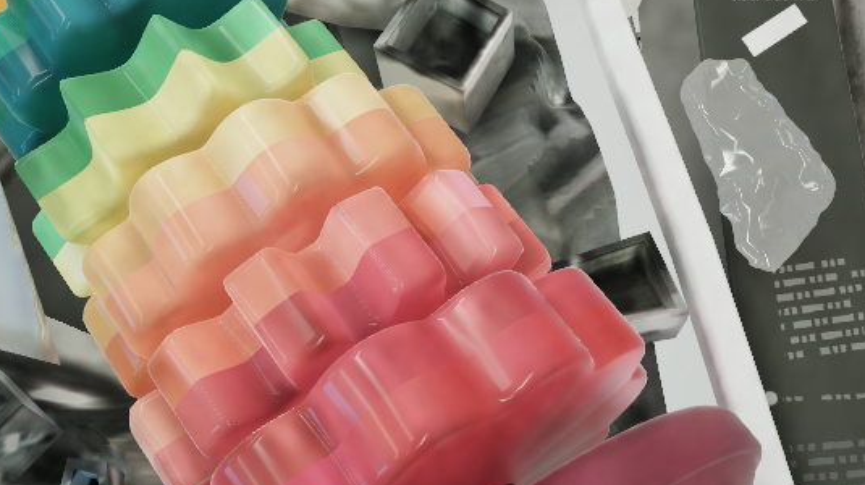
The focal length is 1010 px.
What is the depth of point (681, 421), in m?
0.238
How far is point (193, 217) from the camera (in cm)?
25.1
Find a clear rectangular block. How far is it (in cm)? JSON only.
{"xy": [5, 430], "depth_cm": 32.0}
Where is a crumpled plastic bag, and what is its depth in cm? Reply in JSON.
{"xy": [767, 220], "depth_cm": 34.7}
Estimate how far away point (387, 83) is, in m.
0.393
